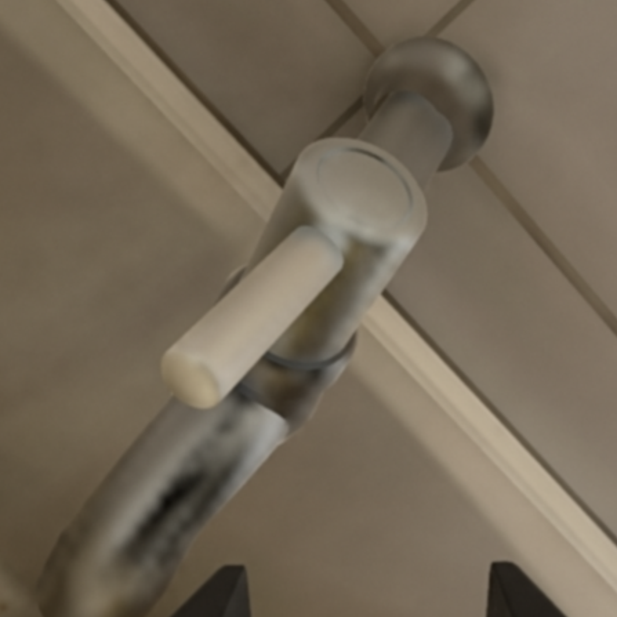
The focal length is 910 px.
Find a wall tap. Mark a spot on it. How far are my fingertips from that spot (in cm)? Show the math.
Where the fingertips would meet: at (368, 600), depth ≈ 11.8 cm
Wall tap: at (142, 547), depth ≈ 16.1 cm
Ahead = object depth - fingertip depth = 16.1 - 11.8 = 4.3 cm
Right of the fingertips ≈ -4.0 cm
Down from the fingertips ≈ -0.1 cm
Total distance = √(ahead² + right² + down²) = √(4.3² + (-4.0)² + (-0.1)²) = 5.9 cm
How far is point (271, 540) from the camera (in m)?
0.39
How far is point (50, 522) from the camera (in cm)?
43.6
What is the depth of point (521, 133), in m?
0.26
